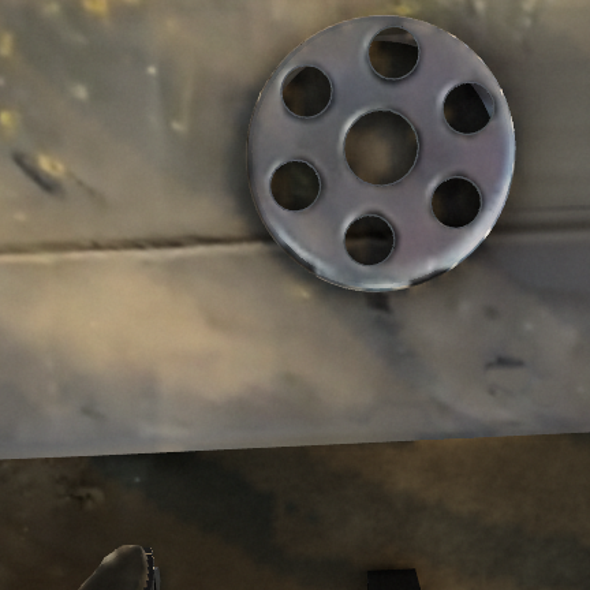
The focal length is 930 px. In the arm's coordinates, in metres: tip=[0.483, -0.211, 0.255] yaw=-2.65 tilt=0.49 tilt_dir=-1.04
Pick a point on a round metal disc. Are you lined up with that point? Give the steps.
Round metal disc: at (419, 93)
Spot straight below the gripper: (372, 364)
Gap right in the image ≈ 0.016 m
Gap up in the image ≈ 0.100 m
Image right, in the arm's axes = (cos(yaw), sin(yaw)) = (cos(-2.65), sin(-2.65)) = (-0.882, -0.472)
Image up, in the arm's axes = (-sin(yaw), cos(yaw)) = (0.472, -0.882)
Move = gap right × image right + gap up × image up = 0.016 × (-0.882, -0.472) + 0.100 × (0.472, -0.882) = (0.033, -0.096) m
Target = tip + move = (0.483, -0.211) + (0.033, -0.096) = (0.516, -0.307) m
Length of the move = √(0.033² + (-0.096)²) = 0.102 m
Lined up (within 0.02 m)? 0.102 ≥ 0.02, so no
